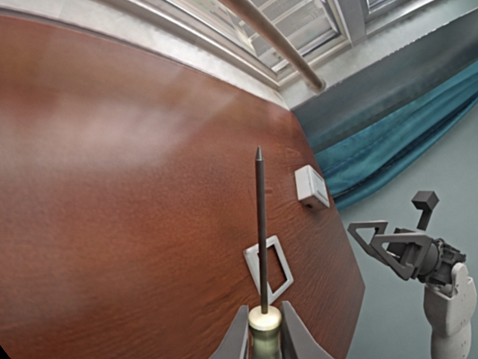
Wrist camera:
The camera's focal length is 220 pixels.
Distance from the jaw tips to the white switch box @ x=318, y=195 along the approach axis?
The white switch box @ x=318, y=195: 0.380 m.
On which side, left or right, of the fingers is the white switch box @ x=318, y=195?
Right, that's it.
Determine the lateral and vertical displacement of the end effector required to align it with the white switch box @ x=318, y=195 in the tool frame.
Move the gripper 0.132 m right and 0.107 m down.
